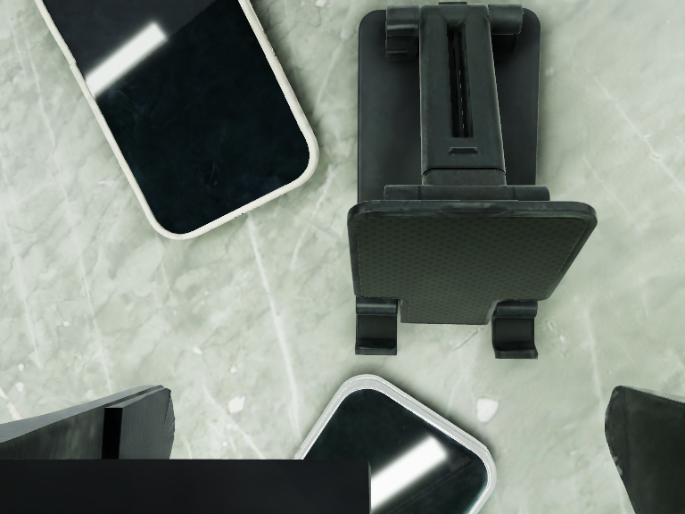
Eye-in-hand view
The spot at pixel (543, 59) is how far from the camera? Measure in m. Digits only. 0.274
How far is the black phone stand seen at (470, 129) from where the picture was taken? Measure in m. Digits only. 0.221
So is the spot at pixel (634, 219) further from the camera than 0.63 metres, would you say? no
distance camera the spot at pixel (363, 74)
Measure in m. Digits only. 0.272
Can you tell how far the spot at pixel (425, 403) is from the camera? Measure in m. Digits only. 0.291
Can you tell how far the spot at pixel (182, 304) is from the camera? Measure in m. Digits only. 0.294
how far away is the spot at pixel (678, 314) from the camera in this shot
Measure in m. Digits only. 0.281
